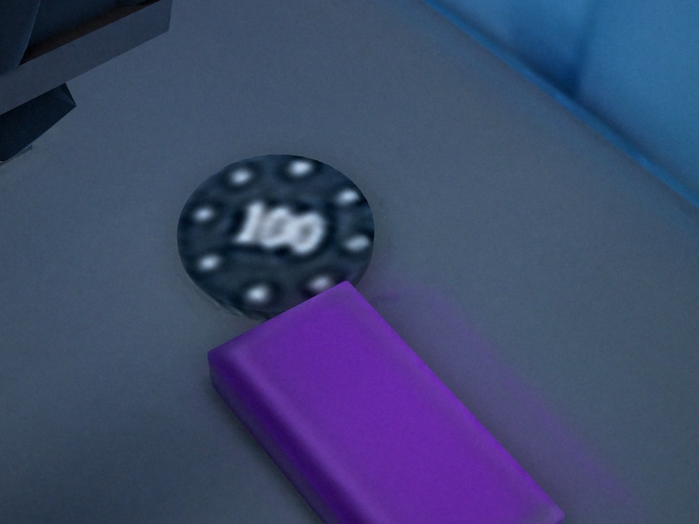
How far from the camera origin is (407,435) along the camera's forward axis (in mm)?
239

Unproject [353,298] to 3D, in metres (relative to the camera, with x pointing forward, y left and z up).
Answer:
(0.253, -0.001, -0.007)

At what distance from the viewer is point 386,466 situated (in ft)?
0.77

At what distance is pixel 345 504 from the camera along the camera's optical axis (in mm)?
233

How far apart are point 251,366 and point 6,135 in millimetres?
144

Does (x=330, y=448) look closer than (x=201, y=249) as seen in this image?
Yes

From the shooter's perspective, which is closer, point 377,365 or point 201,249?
point 377,365

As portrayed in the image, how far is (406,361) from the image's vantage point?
0.25 metres

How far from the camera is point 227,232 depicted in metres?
0.27

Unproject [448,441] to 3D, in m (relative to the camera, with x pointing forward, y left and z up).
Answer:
(0.238, -0.017, -0.031)

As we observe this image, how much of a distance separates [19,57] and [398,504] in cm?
15.1

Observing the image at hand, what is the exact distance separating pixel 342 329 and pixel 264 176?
0.154 feet

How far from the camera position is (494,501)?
0.760 ft

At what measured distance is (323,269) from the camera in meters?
0.27

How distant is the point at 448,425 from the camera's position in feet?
0.79

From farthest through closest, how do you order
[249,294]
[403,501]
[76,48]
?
[249,294] > [403,501] > [76,48]

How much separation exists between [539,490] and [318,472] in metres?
0.04
